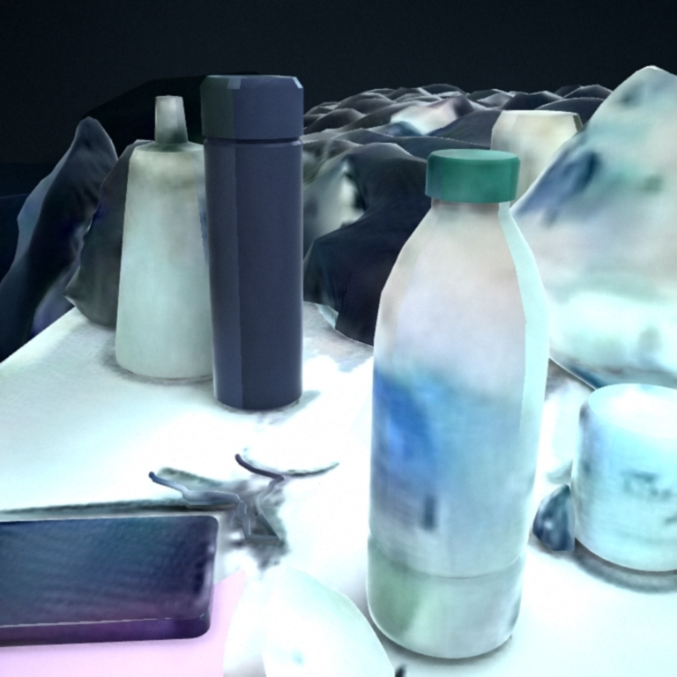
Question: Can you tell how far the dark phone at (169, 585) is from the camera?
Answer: 36.0 cm

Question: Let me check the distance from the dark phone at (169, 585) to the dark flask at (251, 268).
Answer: 22.6 cm

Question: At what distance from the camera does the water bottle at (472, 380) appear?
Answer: 28.7 cm

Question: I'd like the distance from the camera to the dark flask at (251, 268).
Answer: 52.0 cm

